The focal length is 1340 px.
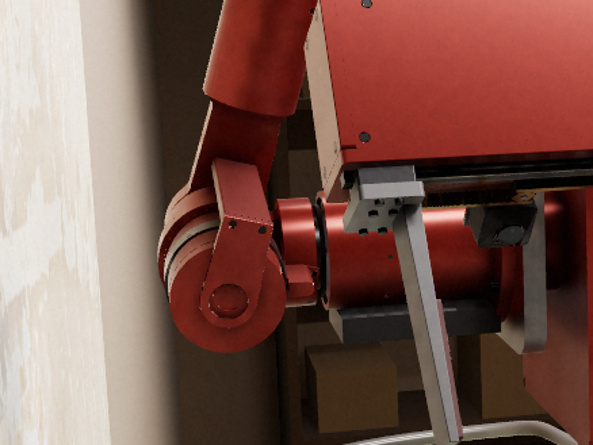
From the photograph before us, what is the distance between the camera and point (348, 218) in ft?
1.742

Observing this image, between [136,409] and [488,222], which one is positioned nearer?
[488,222]

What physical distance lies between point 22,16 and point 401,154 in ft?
1.738

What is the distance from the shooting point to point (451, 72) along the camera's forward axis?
0.531 m

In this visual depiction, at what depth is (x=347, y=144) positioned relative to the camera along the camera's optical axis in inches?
20.19

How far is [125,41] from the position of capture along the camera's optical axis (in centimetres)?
223.8

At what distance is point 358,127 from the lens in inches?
20.31

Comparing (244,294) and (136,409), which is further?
(136,409)

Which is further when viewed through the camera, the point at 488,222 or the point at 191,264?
the point at 191,264

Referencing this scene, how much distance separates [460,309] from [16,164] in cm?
31.4

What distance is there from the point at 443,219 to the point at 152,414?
1.594m

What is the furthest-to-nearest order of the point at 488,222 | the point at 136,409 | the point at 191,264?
1. the point at 136,409
2. the point at 191,264
3. the point at 488,222

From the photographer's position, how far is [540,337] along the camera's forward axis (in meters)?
0.874

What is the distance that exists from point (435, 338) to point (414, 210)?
5.2 centimetres

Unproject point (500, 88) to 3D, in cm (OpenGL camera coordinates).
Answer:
(8.2, 5.4, -53.1)

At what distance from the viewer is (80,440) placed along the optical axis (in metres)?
1.192

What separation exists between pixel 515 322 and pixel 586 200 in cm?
10.1

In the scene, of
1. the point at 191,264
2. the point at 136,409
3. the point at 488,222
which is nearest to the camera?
the point at 488,222

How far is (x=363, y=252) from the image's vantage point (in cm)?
88.2

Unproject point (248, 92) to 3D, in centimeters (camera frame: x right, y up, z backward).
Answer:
(-3.2, 8.8, -90.4)

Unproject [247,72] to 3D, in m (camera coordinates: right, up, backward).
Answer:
(-0.033, 0.101, -0.900)

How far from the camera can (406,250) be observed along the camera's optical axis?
519 millimetres

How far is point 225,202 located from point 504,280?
19.2cm
